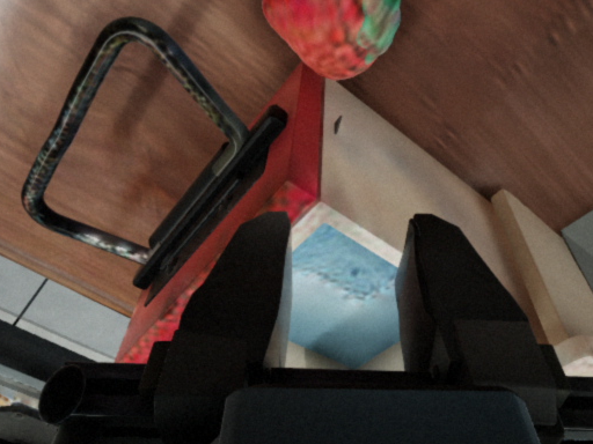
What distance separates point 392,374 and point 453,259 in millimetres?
28

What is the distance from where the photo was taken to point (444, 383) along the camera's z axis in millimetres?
82

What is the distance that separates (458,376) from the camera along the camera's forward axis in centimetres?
8.1

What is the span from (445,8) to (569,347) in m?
0.13

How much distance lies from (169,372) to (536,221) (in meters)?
0.21

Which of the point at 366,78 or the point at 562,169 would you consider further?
the point at 562,169

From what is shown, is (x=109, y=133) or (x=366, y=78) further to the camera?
(x=109, y=133)

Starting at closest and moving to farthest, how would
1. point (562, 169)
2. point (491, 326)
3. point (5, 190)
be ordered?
point (491, 326) < point (562, 169) < point (5, 190)

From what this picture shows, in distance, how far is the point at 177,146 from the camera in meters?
0.23

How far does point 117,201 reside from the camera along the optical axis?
255mm

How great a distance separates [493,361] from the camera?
76mm

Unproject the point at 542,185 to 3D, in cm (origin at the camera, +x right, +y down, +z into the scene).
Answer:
(11.9, -1.8, 23.4)

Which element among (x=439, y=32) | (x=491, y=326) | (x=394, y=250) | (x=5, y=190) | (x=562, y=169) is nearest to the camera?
(x=491, y=326)

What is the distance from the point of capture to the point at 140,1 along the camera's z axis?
191 mm

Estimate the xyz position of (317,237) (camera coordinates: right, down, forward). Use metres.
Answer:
(0.009, 0.007, 0.208)

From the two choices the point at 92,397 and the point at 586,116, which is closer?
the point at 92,397

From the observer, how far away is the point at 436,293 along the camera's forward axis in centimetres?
9.1

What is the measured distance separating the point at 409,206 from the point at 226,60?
0.316 feet

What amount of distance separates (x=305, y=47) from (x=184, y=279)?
8.8 cm

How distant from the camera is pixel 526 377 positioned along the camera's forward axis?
0.07m

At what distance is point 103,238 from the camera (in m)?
0.21

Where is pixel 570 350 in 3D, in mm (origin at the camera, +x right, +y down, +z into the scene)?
(86, 41, 152)

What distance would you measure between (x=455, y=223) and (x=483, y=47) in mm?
71
